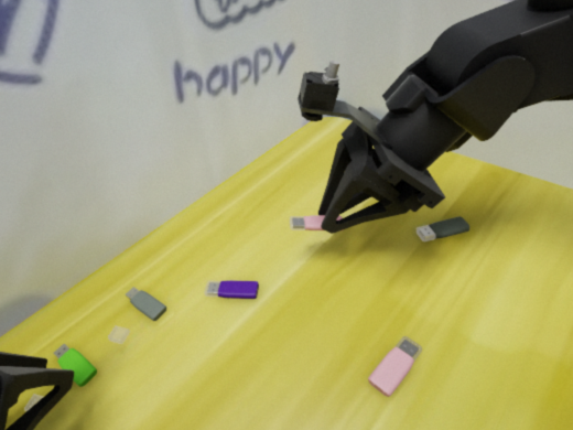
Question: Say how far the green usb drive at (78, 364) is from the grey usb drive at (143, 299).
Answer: 80mm

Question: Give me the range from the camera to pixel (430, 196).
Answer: 303mm

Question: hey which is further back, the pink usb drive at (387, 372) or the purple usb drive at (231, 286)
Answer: the purple usb drive

